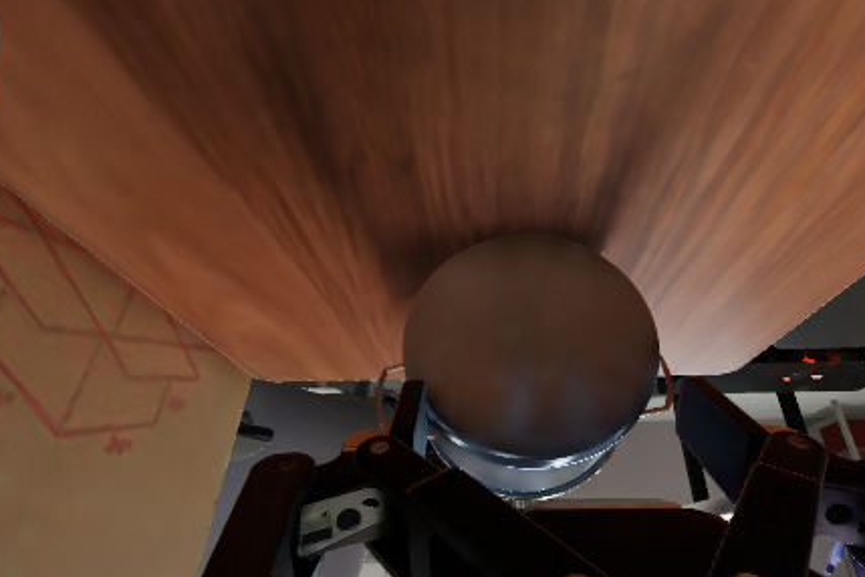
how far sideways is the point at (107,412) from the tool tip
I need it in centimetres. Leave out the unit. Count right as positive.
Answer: -19.9
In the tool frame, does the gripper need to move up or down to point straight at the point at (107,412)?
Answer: down
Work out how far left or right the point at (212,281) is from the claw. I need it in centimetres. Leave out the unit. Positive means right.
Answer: -14.8
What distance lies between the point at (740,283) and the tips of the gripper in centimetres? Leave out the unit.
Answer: 12.1
